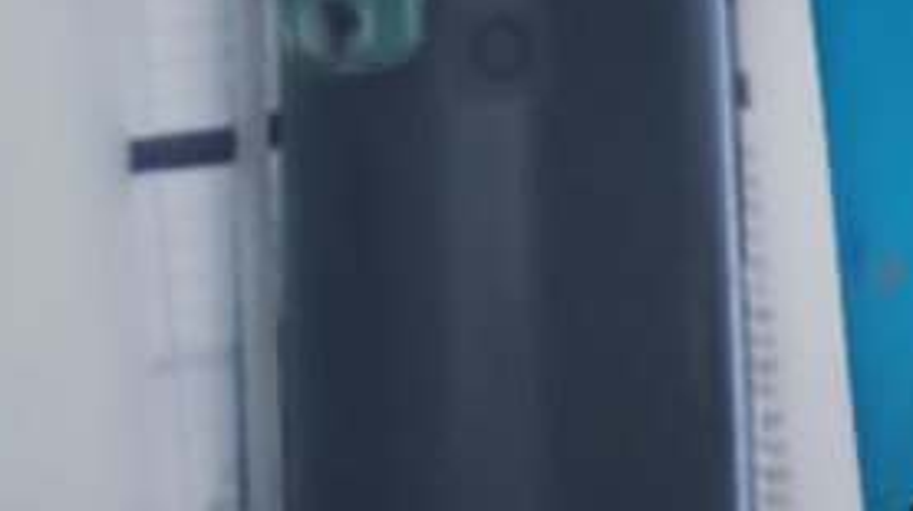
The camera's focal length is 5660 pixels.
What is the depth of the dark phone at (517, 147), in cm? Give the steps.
Real span: about 7.5 cm
Edge pixels: (267, 158), (730, 139)
Apparent span = sqrt((730 - 267)^2 + (158 - 139)^2) = 463 px
Depth = focal length * real span / apparent span = 5660 * 7.5 / 463 = 91.7 cm
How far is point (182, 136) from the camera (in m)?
0.921
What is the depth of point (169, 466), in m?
0.917
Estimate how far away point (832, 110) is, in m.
0.925
